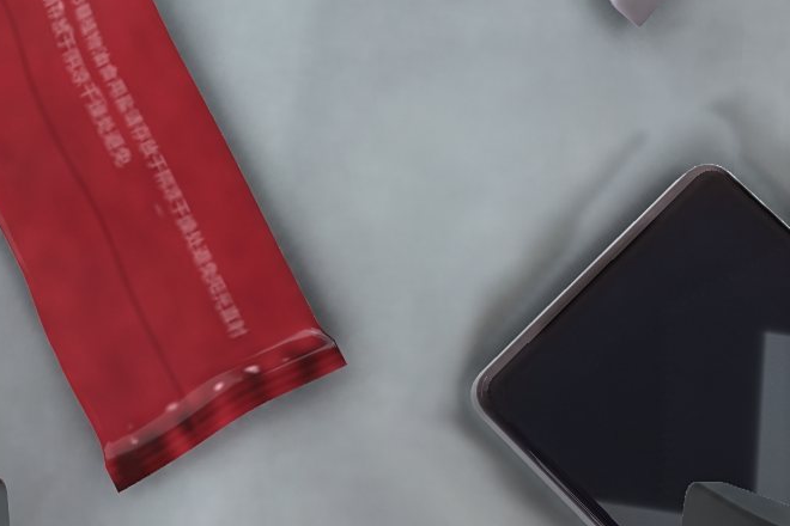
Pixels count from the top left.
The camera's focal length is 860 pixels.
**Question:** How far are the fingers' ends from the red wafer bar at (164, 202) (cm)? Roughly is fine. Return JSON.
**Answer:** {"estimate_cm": 9}

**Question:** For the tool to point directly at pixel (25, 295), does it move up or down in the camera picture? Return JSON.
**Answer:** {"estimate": "up"}

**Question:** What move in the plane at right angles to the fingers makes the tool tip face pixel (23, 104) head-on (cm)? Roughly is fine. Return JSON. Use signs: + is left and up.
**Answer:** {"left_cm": 6, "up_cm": 5}

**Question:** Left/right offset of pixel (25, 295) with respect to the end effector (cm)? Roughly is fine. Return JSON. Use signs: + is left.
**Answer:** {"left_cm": 6}

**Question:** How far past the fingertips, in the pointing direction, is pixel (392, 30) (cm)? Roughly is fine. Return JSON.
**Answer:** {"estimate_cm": 10}

